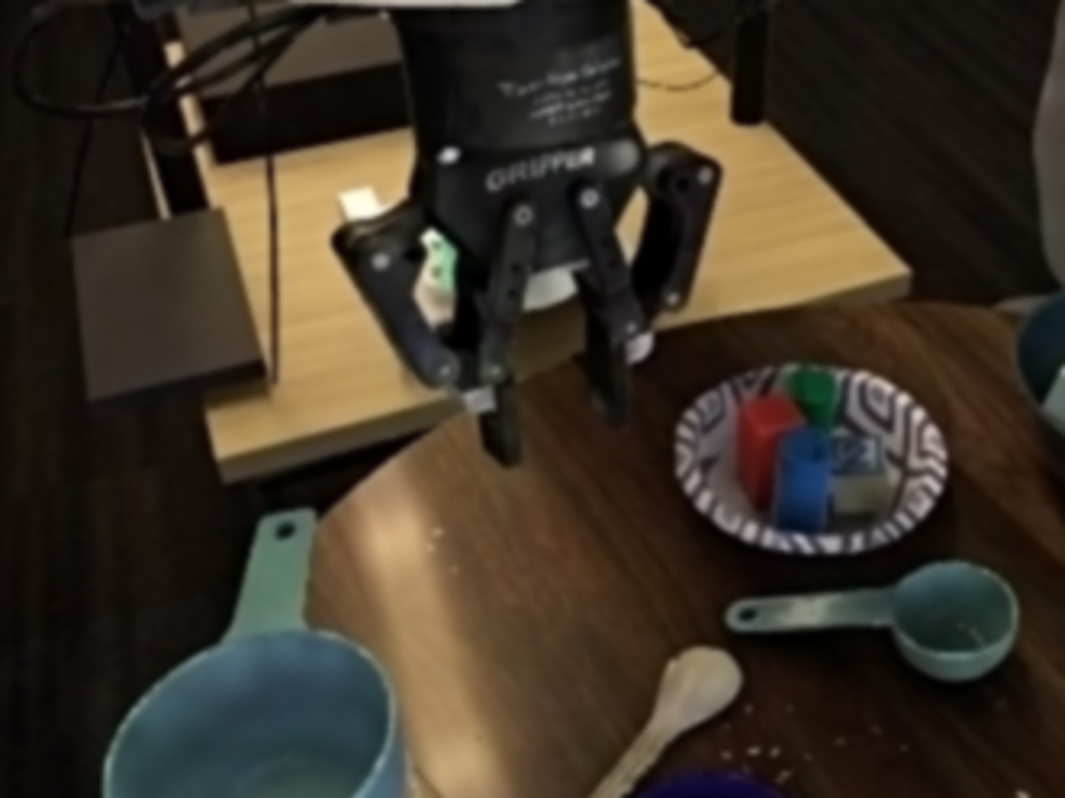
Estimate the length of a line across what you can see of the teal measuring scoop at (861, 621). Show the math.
Actual size ≈ 14.4 cm
Endpoints: (727, 621), (1016, 621)
Size in pixels = 1016 - 727 = 289 px
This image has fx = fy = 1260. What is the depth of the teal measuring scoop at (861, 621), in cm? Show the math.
Depth = focal length · actual size / size in pixels = 1260 · 14.4 / 289 = 62.8 cm
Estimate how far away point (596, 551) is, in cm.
69.8
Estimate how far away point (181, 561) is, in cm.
212.1
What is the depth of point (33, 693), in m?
1.92
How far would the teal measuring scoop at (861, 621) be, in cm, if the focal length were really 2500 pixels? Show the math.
Depth = focal length · actual size / size in pixels = 2500 · 14.4 / 289 = 124.6 cm
